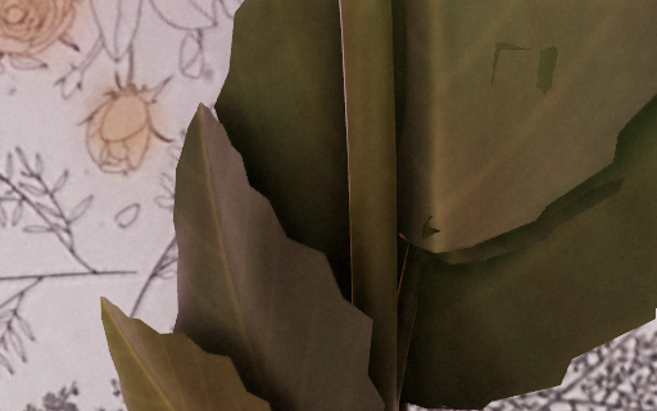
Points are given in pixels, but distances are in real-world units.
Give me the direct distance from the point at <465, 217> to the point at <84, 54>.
13.6 cm
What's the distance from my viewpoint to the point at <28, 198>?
18.1 cm
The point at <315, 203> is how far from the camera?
7.8 cm
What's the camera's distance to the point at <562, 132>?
6.1 cm
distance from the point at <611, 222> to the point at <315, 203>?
3.0 cm
